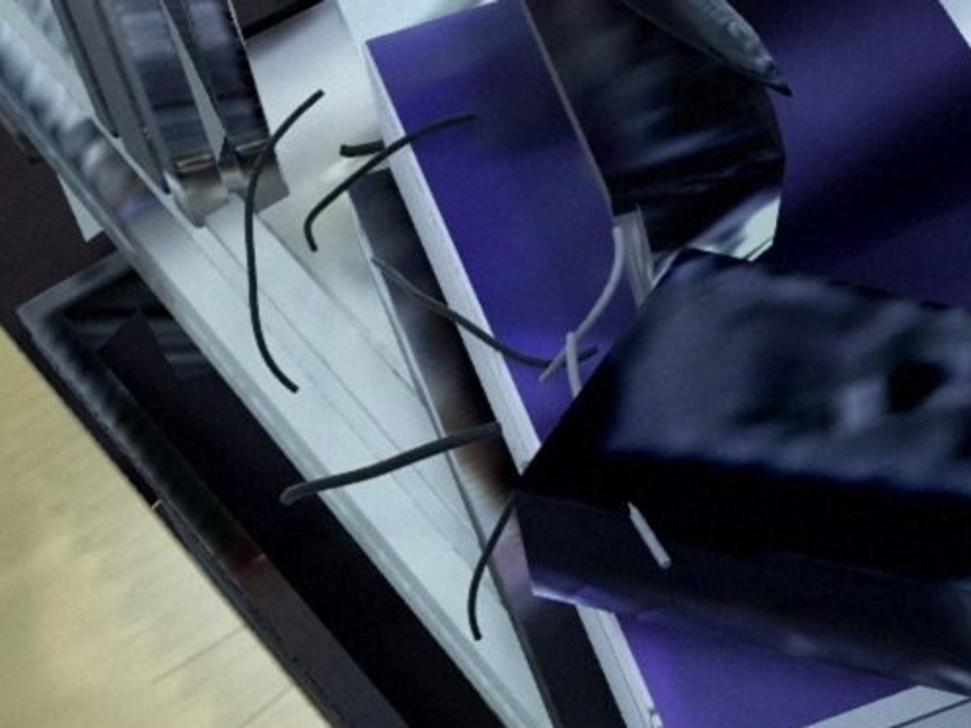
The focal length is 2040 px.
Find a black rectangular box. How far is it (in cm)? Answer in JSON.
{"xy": [802, 464], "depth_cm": 48.1}
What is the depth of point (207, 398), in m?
1.096
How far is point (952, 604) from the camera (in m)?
0.468
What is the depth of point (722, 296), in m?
0.509
